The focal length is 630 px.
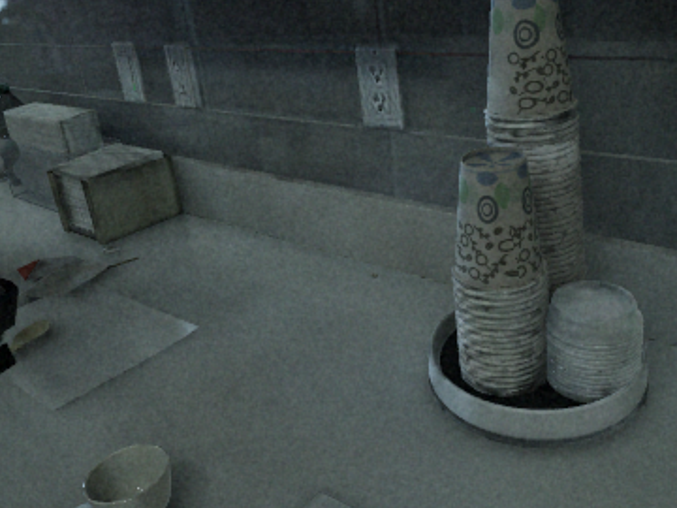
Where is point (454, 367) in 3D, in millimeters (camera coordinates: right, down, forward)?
(120, 115, 652)

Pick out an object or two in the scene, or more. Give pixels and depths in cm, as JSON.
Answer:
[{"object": "white teacup", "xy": [123, 492], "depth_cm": 58.5}, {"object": "white paper napkin", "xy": [89, 330], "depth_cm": 87.7}, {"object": "round white tray", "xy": [561, 416], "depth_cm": 54.5}]

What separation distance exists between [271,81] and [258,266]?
11.01 inches

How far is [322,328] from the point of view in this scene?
80.0cm

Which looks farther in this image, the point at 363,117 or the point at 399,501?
the point at 363,117

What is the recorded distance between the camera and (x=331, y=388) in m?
0.689

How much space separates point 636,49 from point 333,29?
1.344 feet

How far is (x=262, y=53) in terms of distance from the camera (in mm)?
952

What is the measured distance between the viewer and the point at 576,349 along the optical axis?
55.4cm

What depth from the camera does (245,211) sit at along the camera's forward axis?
43.71 inches

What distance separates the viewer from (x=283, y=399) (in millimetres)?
686

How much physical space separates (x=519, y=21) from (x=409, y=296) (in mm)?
415

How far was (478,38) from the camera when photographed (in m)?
0.690

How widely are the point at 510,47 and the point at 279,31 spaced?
466mm

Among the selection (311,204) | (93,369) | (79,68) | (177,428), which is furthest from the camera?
(79,68)

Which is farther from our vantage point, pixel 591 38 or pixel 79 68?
pixel 79 68

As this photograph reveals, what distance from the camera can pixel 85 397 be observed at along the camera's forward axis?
0.745 meters

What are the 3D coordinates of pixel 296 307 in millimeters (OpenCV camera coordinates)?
(-52, 68, 856)
